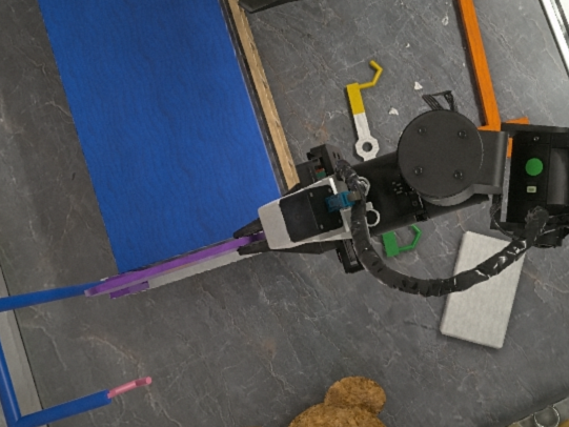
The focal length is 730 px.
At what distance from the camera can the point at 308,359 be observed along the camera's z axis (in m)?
0.852

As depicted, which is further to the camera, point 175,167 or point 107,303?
point 107,303

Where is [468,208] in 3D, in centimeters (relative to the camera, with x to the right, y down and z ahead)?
(21.3, -0.5, 83.8)

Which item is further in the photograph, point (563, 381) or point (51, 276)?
point (51, 276)

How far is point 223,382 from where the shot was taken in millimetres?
862

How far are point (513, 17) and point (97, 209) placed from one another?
1.773 ft

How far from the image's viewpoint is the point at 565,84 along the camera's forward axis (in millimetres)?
831

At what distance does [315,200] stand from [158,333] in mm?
449

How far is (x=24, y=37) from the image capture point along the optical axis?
90.0 centimetres

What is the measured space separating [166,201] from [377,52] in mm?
303

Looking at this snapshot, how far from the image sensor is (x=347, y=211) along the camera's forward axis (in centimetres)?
54.6

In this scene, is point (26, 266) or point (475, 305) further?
point (26, 266)

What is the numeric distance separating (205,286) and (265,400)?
0.148 m

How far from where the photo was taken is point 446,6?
848 mm

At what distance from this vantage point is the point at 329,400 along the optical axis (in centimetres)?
78.2

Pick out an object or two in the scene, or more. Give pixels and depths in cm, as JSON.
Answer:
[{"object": "bed", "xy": [180, 177], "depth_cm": 77.2}]

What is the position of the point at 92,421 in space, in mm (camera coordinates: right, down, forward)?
(-222, 240, 877)

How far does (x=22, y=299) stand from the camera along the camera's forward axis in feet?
1.917
